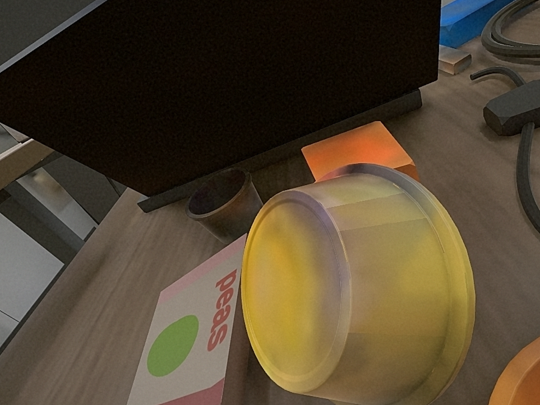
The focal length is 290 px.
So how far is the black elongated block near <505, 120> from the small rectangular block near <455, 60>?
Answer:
143 mm.
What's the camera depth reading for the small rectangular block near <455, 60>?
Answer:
305 mm.
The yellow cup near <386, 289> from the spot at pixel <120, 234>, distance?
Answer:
365 mm.
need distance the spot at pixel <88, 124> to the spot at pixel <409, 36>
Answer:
257 mm.
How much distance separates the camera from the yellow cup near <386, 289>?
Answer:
78 mm.
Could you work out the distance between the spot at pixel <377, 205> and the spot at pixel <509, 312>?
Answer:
90 mm.
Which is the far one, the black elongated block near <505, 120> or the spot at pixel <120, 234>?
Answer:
The spot at pixel <120, 234>.
